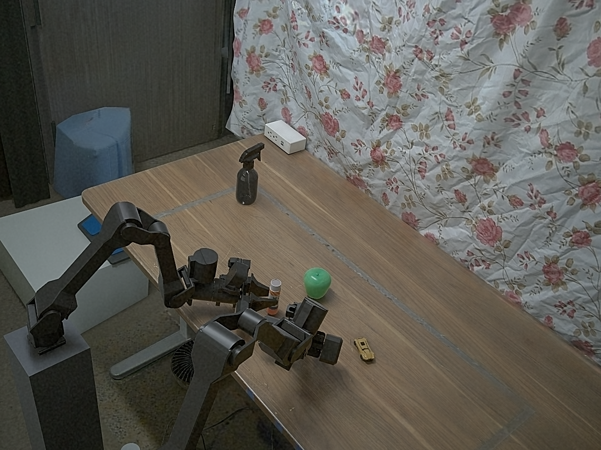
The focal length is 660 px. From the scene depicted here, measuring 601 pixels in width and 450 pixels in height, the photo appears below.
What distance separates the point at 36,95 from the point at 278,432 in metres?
1.868

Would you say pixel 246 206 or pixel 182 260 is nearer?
pixel 182 260

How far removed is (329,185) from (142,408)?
107.1 centimetres

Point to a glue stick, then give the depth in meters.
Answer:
(272,295), 1.578 meters

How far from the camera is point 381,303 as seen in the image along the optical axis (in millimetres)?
1703

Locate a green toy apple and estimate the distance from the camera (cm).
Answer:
[318, 277], 164.4 cm

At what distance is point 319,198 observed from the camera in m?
2.026

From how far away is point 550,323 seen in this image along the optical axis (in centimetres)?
170.1

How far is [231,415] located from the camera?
92.86 inches

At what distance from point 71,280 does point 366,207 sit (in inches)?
37.26

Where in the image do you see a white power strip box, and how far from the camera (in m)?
(294, 142), 2.179 m

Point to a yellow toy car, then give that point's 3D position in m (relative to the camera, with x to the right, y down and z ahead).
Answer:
[367,357], at (0.156, 0.309, 1.539)

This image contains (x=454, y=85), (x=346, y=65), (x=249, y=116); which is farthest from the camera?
(x=249, y=116)

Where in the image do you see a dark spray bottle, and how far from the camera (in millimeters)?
(243, 197), 1932 millimeters

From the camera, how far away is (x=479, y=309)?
172.4cm

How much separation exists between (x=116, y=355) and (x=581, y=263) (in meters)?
1.745

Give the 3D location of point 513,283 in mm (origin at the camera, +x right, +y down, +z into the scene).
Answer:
(563, 155, 1749)

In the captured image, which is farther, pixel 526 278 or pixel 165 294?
pixel 526 278

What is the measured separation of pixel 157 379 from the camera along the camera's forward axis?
2489mm

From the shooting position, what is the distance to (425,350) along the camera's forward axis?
1.593 metres

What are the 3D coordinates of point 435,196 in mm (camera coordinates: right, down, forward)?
(374, -80, 1838)

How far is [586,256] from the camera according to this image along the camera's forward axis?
1556mm
